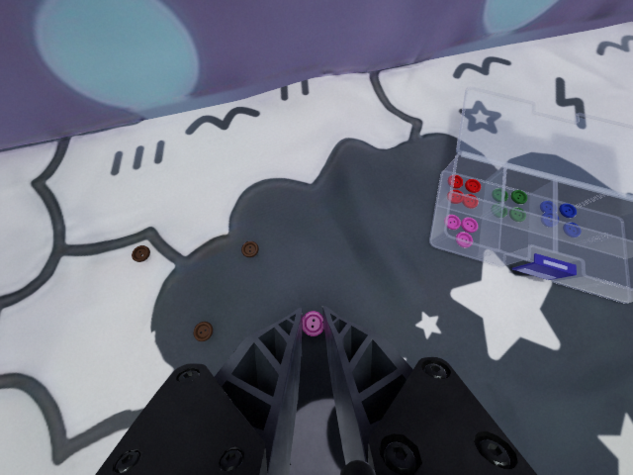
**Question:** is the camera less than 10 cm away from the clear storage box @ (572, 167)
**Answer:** no

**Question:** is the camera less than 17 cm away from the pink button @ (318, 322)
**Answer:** yes

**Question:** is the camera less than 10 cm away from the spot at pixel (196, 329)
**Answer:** no

